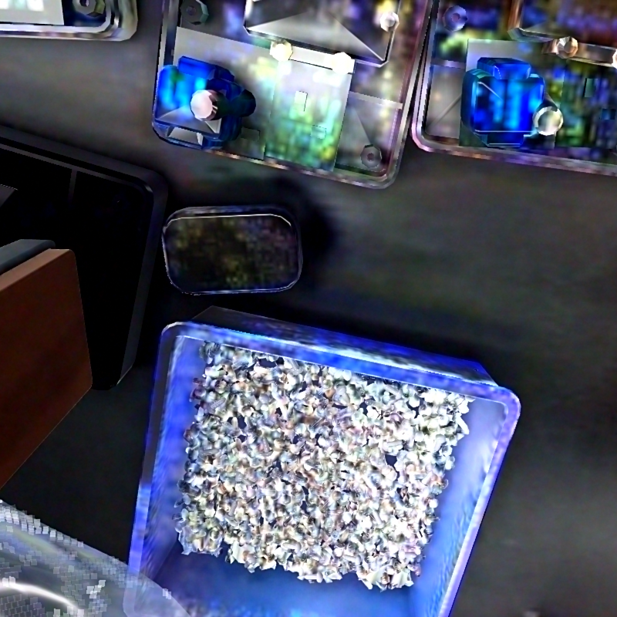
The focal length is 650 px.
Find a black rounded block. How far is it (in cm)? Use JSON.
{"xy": [243, 262], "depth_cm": 20.9}
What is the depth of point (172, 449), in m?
0.216
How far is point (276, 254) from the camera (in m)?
0.209
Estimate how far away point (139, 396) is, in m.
0.237
